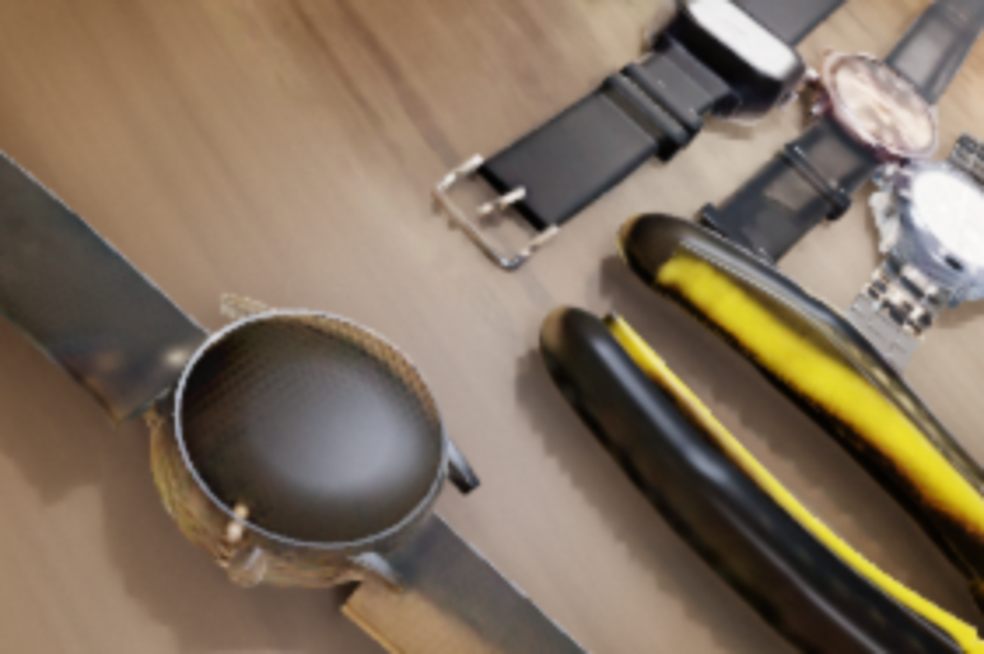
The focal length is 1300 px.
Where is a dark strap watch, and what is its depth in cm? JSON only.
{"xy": [299, 456], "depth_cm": 19.3}
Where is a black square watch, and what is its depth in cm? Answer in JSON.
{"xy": [758, 43], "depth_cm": 33.7}
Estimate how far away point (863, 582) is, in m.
0.227
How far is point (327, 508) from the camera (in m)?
0.190
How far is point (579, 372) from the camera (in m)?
0.234
